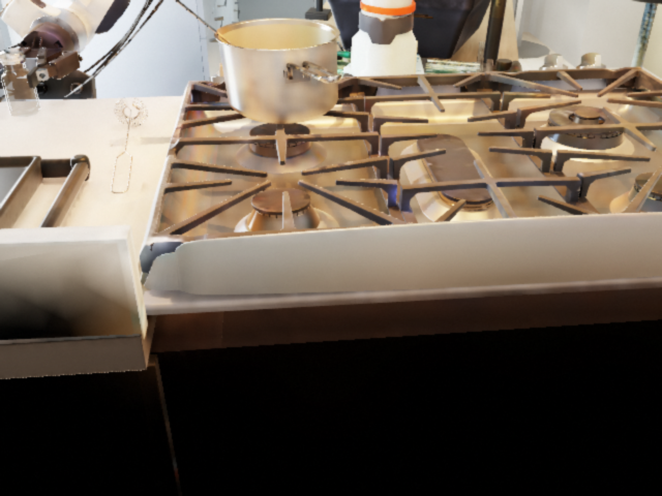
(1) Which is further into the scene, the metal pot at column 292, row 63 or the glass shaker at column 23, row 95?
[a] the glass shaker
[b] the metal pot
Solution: [a] the glass shaker
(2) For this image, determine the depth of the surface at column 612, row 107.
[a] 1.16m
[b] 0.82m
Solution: [a] 1.16m
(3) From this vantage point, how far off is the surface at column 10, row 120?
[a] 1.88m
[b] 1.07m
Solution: [b] 1.07m
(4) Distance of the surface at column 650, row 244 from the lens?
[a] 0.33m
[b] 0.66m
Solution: [b] 0.66m
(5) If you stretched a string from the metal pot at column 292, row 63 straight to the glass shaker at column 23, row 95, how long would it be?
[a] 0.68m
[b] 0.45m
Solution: [b] 0.45m
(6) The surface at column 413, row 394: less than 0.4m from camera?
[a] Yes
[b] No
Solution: [b] No
